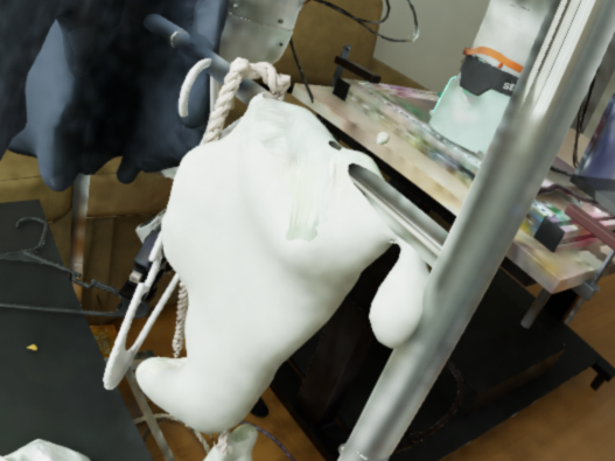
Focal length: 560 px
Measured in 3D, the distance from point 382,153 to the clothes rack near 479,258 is 26.9 inches.
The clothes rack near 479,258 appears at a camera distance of 8.7 inches.
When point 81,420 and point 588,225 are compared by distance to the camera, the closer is point 81,420.
